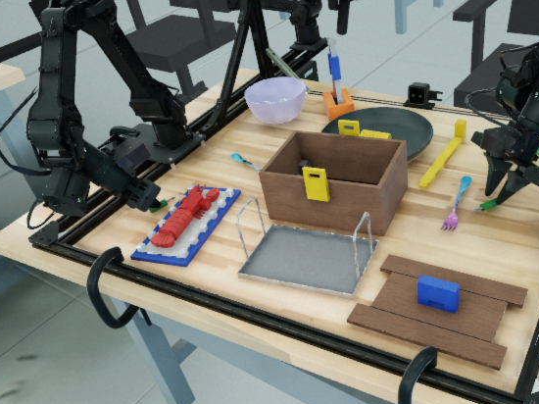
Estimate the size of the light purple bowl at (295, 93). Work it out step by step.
Real size ~ 13.8 cm
Edge pixels: (245, 100), (304, 100)
Size in pixels = 304 - 245 = 59 px
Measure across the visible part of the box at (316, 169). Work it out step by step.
Real size ~ 27.0 cm
Edge pixels: (266, 162), (407, 184)
Size in pixels = sqrt((407 - 266)**2 + (184 - 162)**2) = 143 px
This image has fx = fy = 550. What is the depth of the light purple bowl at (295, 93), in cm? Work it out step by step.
Depth = focal length * real size / size in pixels = 550 * 13.8 / 59 = 128.6 cm
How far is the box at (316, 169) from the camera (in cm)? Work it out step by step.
Depth = focal length * real size / size in pixels = 550 * 27.0 / 143 = 103.8 cm
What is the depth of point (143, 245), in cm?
100.5
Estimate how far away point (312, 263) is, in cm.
94.6
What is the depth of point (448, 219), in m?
1.001
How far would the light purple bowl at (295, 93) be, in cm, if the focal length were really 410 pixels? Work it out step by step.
Depth = focal length * real size / size in pixels = 410 * 13.8 / 59 = 95.9 cm
